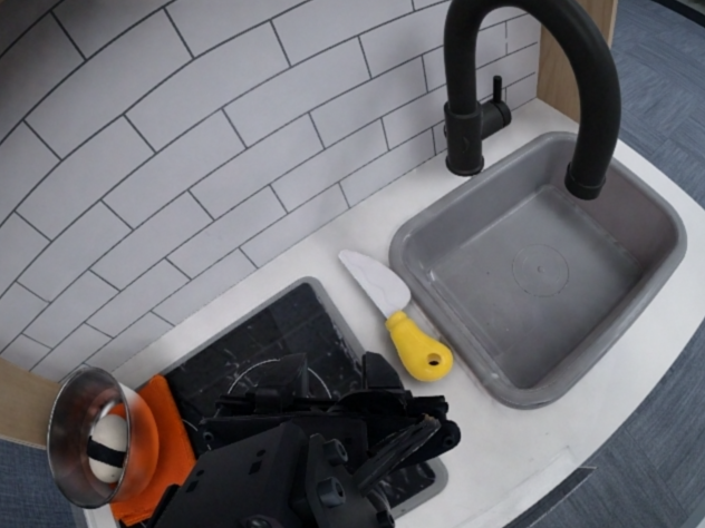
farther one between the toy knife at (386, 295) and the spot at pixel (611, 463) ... spot at pixel (611, 463)
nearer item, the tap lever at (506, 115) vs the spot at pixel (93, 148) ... spot at pixel (93, 148)
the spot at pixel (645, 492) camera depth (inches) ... 21.3
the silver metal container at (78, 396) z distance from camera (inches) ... 9.8
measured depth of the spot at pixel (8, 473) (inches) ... 8.6
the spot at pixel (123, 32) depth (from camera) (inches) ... 5.4
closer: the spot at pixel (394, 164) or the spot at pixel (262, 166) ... spot at pixel (262, 166)
